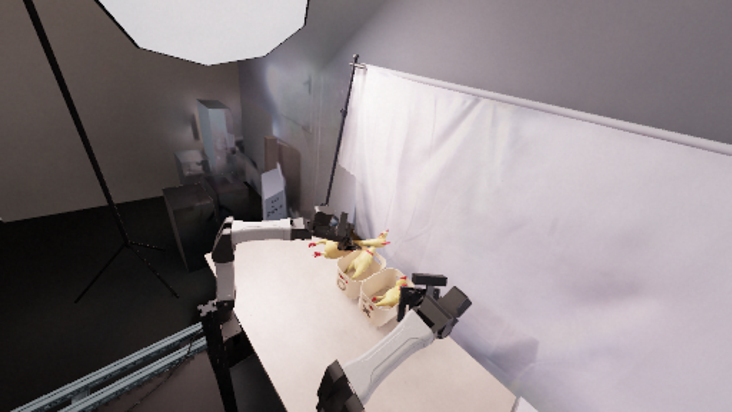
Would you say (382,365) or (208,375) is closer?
(382,365)

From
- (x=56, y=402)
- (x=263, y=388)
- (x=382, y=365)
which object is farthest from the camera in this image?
(x=263, y=388)

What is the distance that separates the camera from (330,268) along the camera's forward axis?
1.353m

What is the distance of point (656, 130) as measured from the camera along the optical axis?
0.653 meters

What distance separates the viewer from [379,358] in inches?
17.75

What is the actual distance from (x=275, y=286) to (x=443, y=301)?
35.31 inches

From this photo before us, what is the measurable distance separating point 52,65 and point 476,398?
2.362 meters

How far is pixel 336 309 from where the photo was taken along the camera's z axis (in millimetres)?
1138

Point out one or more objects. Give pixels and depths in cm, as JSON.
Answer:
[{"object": "yellow rubber chicken", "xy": [335, 253], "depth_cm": 97.0}]

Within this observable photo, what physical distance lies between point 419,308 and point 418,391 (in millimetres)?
622

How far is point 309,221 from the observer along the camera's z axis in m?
0.896

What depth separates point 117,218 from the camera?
5.175 ft

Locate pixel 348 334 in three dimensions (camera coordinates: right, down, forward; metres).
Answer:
(-0.078, 0.556, 1.048)

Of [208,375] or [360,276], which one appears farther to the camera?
[360,276]

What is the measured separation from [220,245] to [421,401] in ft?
2.922

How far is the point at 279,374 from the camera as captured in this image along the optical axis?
87.4cm

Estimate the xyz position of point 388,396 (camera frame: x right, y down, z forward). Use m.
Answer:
(0.080, 0.692, 0.875)

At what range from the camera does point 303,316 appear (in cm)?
107.8
